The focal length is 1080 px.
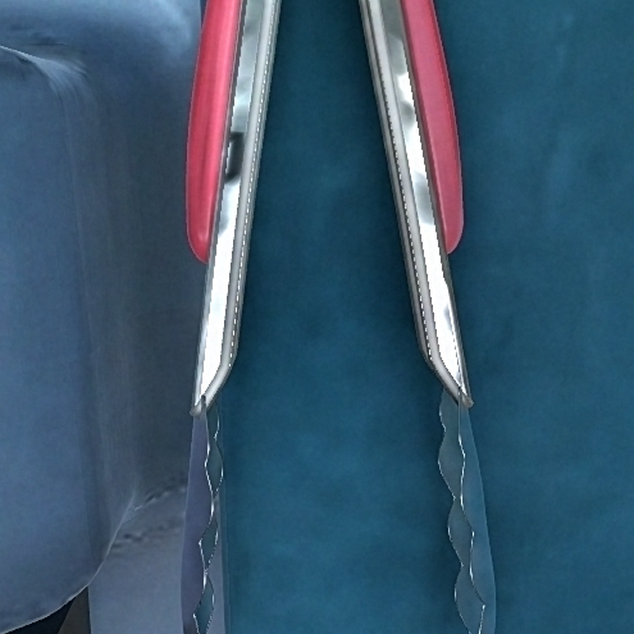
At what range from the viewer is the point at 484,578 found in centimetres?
23.7

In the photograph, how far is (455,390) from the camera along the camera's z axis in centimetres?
23.5

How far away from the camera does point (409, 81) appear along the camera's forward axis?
23.0 cm

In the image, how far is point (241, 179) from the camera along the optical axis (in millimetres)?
231

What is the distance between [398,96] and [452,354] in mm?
56

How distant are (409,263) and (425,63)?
4.6 cm

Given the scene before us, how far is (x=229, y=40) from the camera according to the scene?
0.228 meters

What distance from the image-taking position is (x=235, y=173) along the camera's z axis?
231mm

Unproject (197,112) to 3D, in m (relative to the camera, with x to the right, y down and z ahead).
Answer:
(-0.025, -0.044, 0.231)

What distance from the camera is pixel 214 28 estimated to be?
229mm

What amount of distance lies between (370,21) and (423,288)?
5.7 cm

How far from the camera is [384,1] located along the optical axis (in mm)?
228

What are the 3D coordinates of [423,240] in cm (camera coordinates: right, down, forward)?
(2.3, -1.6, 23.3)

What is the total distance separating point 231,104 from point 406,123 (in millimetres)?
37

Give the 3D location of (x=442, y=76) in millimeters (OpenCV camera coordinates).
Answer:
(27, -51, 232)

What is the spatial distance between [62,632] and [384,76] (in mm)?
415

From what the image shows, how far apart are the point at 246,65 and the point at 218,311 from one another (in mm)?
52

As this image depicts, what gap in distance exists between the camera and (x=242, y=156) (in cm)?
23.1
